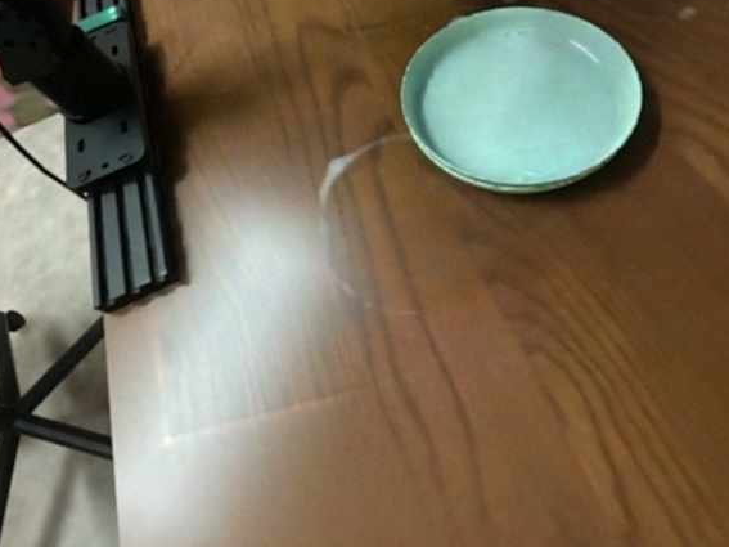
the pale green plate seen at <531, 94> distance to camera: 34.9 cm
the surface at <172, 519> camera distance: 33.1 cm
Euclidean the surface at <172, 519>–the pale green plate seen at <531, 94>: 38.8 cm
